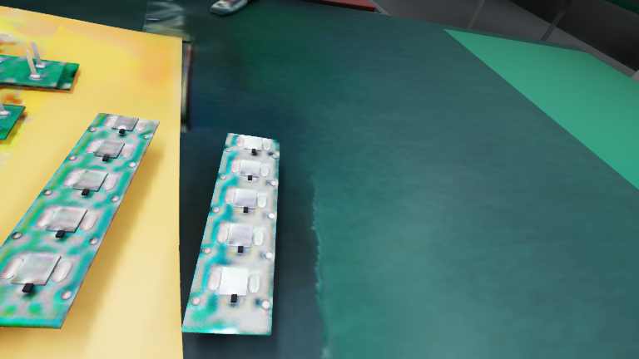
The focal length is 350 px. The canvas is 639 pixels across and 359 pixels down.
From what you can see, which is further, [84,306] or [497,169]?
[497,169]

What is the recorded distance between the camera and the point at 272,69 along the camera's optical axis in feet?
1.381

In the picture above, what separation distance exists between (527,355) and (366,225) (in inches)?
5.13

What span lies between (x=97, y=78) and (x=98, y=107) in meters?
0.047

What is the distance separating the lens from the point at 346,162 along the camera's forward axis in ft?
1.047

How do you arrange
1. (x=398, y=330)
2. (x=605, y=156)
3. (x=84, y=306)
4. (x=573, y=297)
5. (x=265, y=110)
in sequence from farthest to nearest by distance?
(x=605, y=156), (x=265, y=110), (x=573, y=297), (x=398, y=330), (x=84, y=306)

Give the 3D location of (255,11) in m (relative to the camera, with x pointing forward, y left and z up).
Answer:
(0.554, 0.103, 0.270)

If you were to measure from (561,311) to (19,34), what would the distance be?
0.515 metres

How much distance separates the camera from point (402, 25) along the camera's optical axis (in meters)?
0.683

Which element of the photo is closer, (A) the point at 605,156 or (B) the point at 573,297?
(B) the point at 573,297

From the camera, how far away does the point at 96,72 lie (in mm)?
323

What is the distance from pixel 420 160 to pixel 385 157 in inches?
1.51

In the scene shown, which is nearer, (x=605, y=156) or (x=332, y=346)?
(x=332, y=346)

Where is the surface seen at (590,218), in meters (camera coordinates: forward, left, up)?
(0.343, -0.268, -0.038)

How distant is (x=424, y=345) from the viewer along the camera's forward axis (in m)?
0.206

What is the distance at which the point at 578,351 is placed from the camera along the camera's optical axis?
227 mm

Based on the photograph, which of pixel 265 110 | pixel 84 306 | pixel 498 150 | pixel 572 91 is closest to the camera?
pixel 84 306

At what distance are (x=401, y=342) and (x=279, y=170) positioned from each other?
0.158m

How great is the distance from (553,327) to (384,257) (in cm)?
12.3

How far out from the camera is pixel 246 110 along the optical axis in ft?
1.131

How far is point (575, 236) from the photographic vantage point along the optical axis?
31.6 centimetres

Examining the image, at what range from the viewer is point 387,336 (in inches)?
8.06

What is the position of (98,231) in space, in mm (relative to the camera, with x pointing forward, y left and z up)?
(181, 115, -27)
